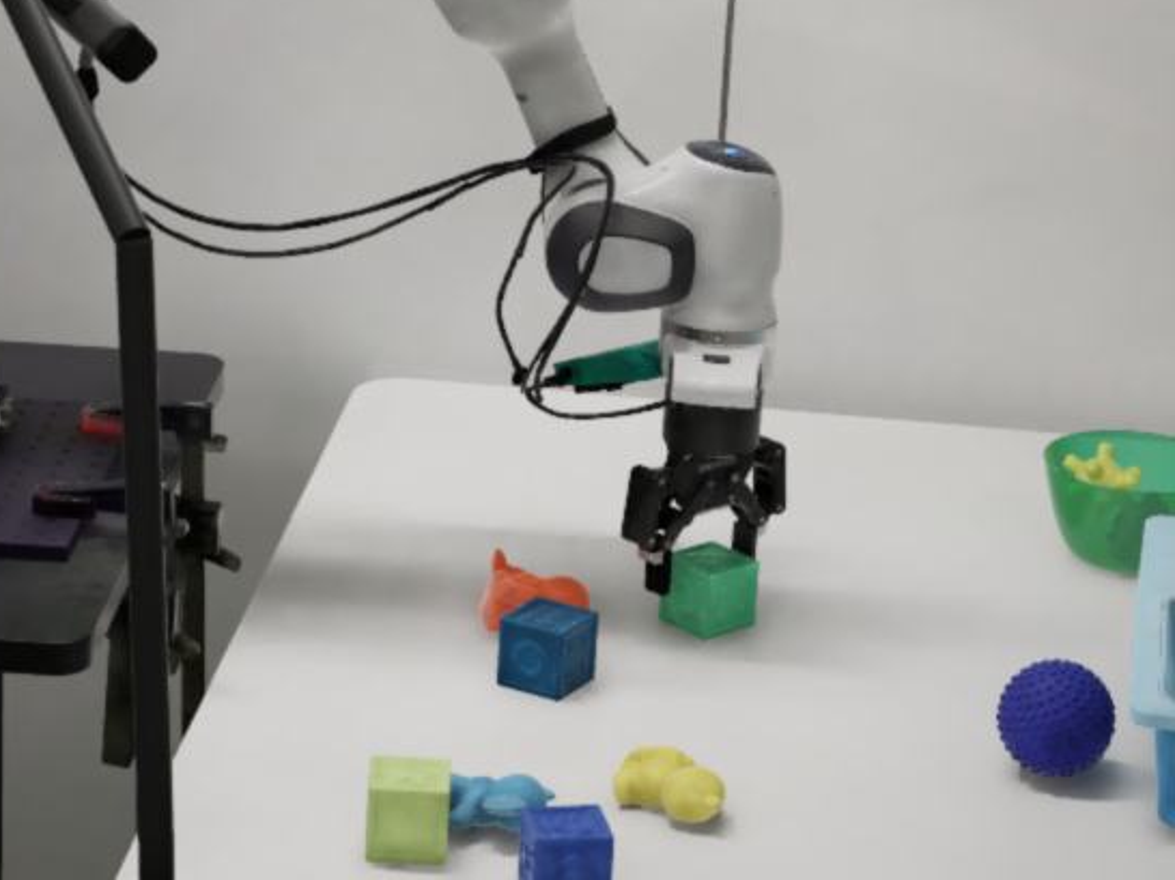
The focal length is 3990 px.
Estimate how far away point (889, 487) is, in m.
3.411
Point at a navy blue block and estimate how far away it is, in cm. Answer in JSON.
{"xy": [562, 663], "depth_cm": 293.5}
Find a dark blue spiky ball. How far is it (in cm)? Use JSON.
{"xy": [1053, 704], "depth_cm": 281.3}
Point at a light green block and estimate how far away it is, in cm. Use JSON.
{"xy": [420, 801], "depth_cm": 265.8}
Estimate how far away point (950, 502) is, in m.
3.382
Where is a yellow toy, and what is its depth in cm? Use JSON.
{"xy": [683, 801], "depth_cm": 273.6}
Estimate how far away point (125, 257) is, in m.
2.287
